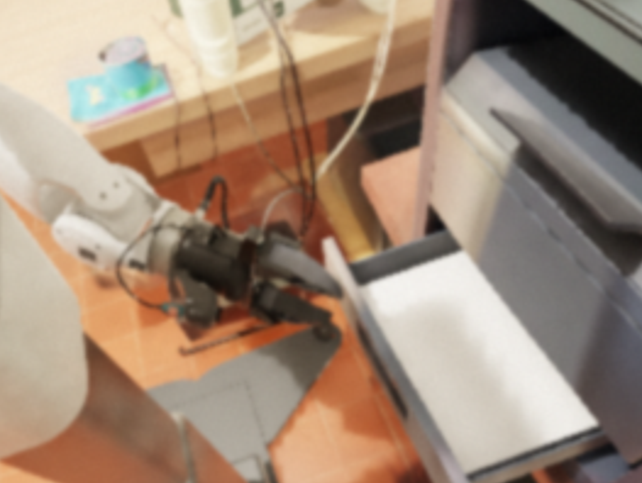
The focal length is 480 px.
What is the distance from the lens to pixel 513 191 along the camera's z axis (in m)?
0.374

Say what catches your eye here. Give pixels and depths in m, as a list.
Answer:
- flat turquoise rectangular slab [89, 93]: 0.851 m

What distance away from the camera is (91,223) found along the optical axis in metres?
0.462

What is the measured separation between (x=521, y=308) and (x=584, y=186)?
0.515 ft

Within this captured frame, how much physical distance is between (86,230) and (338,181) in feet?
4.031

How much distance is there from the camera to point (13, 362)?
25.1 centimetres

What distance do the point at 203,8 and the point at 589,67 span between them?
58.6 cm

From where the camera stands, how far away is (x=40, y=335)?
11.07 inches

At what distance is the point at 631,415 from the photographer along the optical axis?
326 millimetres

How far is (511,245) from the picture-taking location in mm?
395

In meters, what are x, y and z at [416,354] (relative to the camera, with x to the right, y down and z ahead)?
(0.089, 0.115, 0.463)

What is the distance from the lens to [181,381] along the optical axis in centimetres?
126.8

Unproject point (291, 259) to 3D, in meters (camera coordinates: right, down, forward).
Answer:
(-0.031, 0.022, 0.461)

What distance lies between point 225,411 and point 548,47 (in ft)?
3.548

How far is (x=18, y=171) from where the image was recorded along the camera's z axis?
45.5 cm
